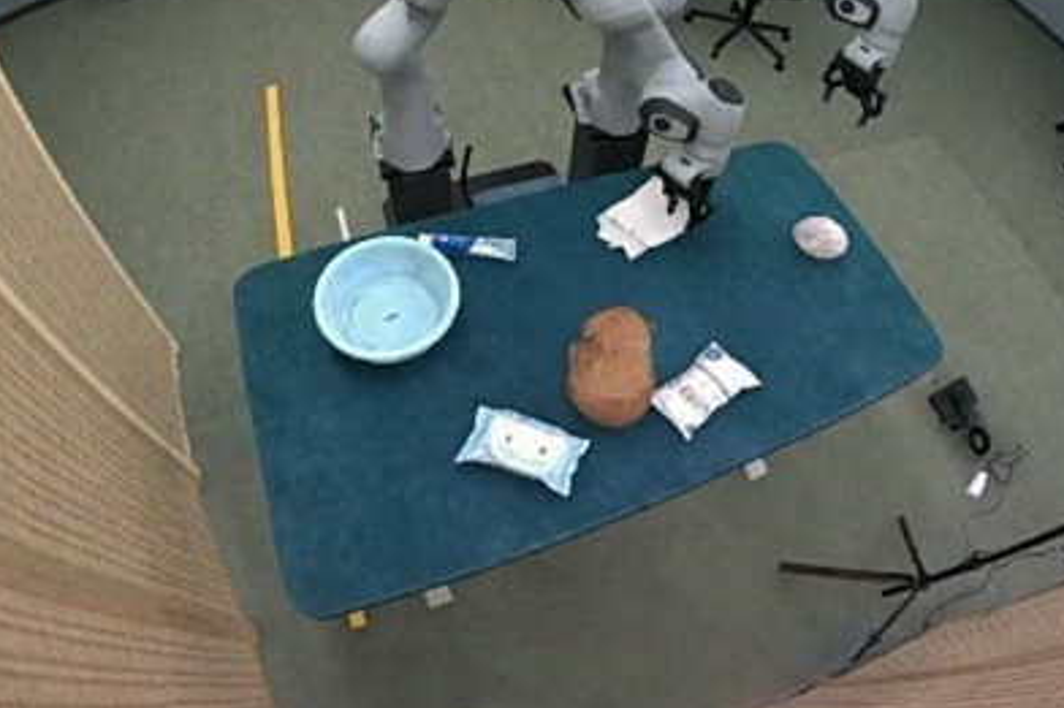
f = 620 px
Grasp planning: width of the brown plush toy?
Answer: roughly 139 millimeters
I'd like the real length of the brown plush toy, please.
Answer: roughly 194 millimeters
Grasp planning: width of the blue basin?
Answer: roughly 258 millimeters
Estimate how far from the lens the blue basin is.
Answer: roughly 1193 millimeters
distance camera the brown plush toy
Answer: roughly 954 millimeters
Camera-to-light blue wet wipes pack at (555, 446) range?
Answer: roughly 974 millimeters
